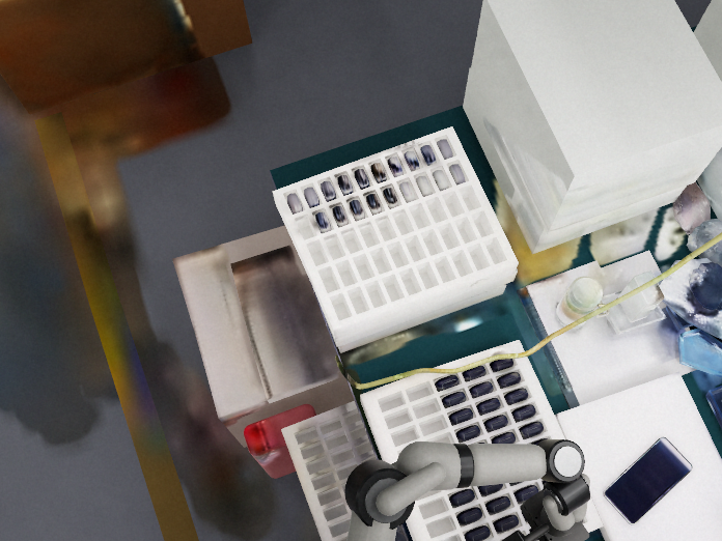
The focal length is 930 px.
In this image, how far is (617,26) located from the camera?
157.4 cm

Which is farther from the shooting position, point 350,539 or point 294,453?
point 294,453

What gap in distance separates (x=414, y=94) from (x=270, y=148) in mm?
482

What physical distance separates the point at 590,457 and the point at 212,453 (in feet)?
3.874

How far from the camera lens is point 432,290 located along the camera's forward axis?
168.0cm

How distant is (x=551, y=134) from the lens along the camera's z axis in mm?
1516

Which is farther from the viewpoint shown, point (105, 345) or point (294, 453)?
point (105, 345)

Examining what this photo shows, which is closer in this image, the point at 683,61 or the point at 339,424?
the point at 683,61

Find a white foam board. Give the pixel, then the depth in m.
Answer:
(688, 534), 1.662 m

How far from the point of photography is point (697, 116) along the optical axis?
1.515m

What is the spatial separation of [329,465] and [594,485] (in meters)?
0.599

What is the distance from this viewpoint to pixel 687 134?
59.20 inches

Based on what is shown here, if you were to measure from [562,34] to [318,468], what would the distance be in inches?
41.07

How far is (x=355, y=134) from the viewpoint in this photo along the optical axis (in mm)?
2854

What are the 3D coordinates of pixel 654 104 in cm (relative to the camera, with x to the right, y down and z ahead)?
(48.4, -27.5, 152.3)

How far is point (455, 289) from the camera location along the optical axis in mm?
1706

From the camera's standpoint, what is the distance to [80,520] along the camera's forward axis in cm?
248.0

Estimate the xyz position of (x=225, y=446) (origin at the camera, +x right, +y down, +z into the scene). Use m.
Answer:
(-0.370, 0.480, 2.540)
